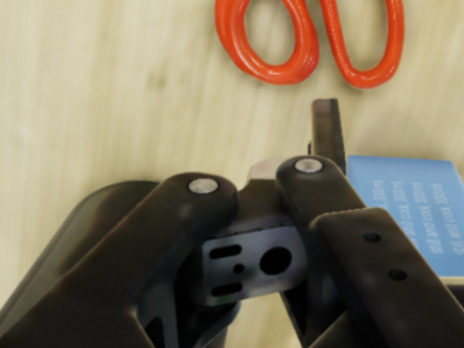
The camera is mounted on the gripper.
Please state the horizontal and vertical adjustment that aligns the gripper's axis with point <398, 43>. 0.4 in to the right, 0.6 in down
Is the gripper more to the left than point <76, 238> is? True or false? False
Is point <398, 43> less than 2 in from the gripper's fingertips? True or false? False
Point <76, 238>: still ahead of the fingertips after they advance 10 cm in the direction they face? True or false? False
